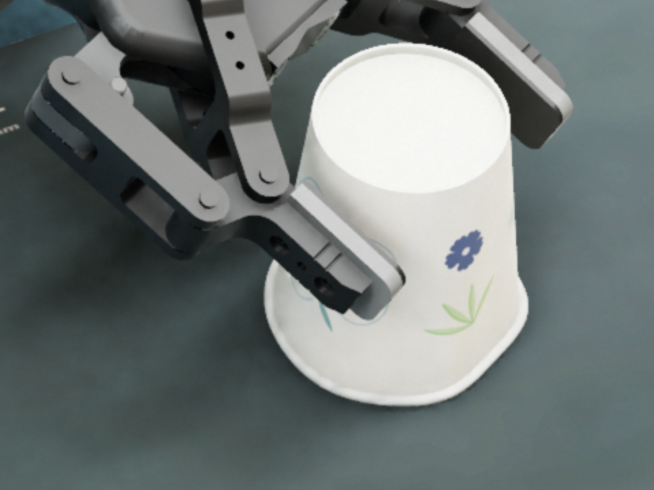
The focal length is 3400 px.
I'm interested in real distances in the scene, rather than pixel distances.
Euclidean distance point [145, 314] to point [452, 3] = 12.6 cm
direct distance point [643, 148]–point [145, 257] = 15.4 cm
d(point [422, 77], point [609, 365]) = 10.4 cm
